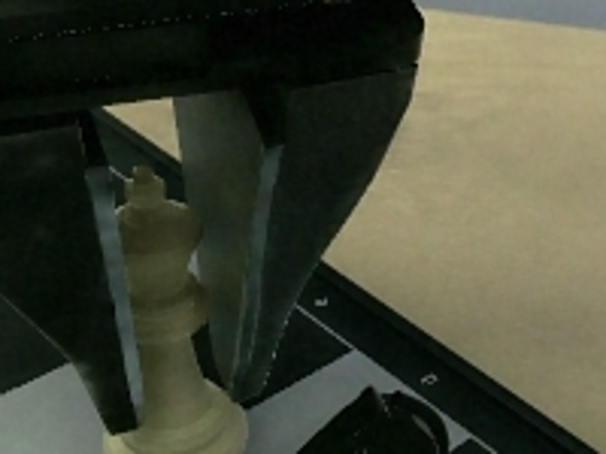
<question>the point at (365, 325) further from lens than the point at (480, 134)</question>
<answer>no</answer>
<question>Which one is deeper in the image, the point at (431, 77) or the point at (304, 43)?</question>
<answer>In terms of distance to the camera, between the point at (304, 43) and the point at (431, 77) the larger belongs to the point at (431, 77).</answer>
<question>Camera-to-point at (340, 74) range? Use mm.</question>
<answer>Seen from the camera, the point at (340, 74) lies at a depth of 154 mm.</answer>
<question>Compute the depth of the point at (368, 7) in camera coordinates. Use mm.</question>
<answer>The camera sees the point at (368, 7) at a depth of 157 mm.</answer>
